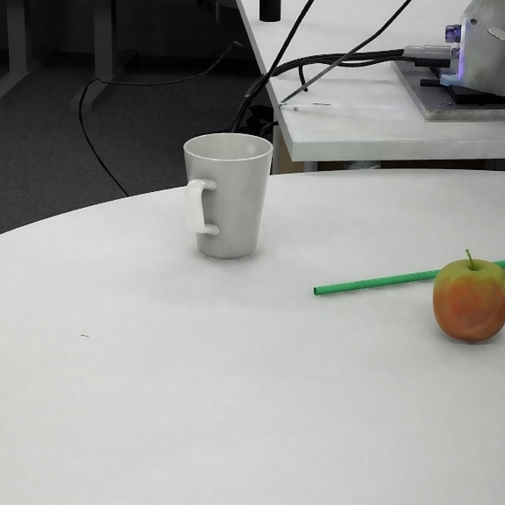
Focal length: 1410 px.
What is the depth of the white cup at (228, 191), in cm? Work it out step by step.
Real size ~ 13.1 cm
Opposite edges: (228, 133), (228, 259)
Size in pixels = 259 - 133 = 126 px
Depth = focal length * real size / size in pixels = 1410 * 13.1 / 126 = 146.6 cm
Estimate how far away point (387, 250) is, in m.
1.427
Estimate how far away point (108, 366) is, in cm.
118.6
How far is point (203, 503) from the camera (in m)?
0.988
